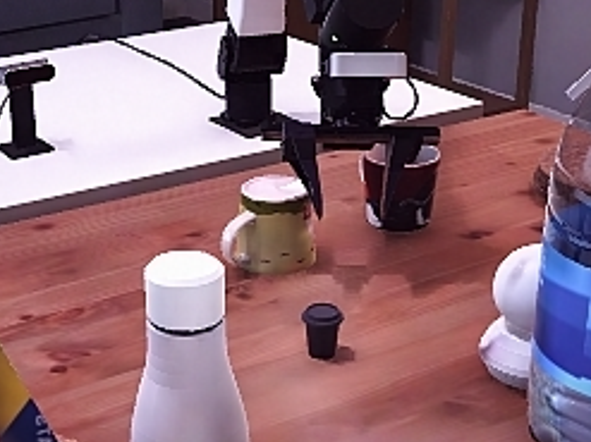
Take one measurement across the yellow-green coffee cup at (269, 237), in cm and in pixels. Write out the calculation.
Real size ~ 10.1 cm
Edges: (269, 177), (269, 274)
Apparent size = 274 - 177 = 97 px
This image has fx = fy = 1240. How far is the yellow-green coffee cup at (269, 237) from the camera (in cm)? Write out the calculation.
Depth = focal length * real size / apparent size = 1240 * 10.1 / 97 = 129.1 cm
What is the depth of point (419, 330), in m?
1.126
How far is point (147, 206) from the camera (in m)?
1.423
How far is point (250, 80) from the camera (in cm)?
159.2
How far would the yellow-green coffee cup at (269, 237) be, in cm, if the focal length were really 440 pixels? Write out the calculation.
Depth = focal length * real size / apparent size = 440 * 10.1 / 97 = 45.8 cm
